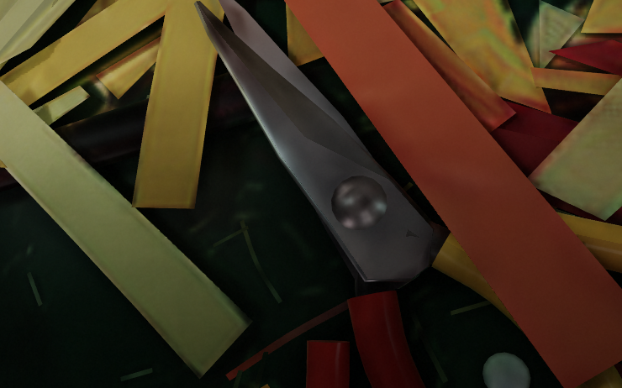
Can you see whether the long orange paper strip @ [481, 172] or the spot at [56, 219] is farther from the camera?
The spot at [56, 219].
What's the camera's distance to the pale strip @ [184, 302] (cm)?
12.4 cm.
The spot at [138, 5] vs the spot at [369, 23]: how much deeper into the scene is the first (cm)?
2.6 cm.
